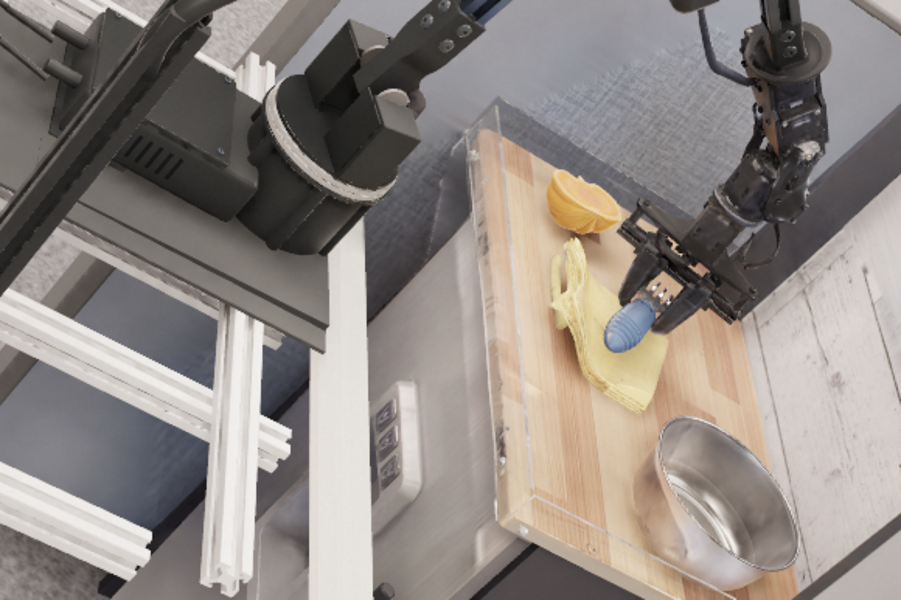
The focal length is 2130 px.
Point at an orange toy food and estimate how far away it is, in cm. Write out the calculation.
Location: (583, 202)
Edges: (547, 189), (615, 223)
Size in the image = √((615 - 547)² + (223 - 189)²) = 76 px
Actual size ≈ 5.6 cm
Distance from the camera = focal length · actual size / size in the image = 2130 · 5.6 / 76 = 156.9 cm
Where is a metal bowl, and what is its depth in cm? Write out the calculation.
Location: (710, 484)
Edges: (641, 461), (796, 559)
Size in the image = √((796 - 641)² + (559 - 461)²) = 183 px
Actual size ≈ 11.8 cm
Distance from the camera = focal length · actual size / size in the image = 2130 · 11.8 / 183 = 137.3 cm
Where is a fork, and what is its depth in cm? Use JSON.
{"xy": [620, 325], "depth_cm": 143.2}
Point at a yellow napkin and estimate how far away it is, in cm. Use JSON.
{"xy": [601, 369], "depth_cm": 144.3}
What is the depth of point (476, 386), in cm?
144.2
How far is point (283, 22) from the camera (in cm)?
158.8
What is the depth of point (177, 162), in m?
1.25
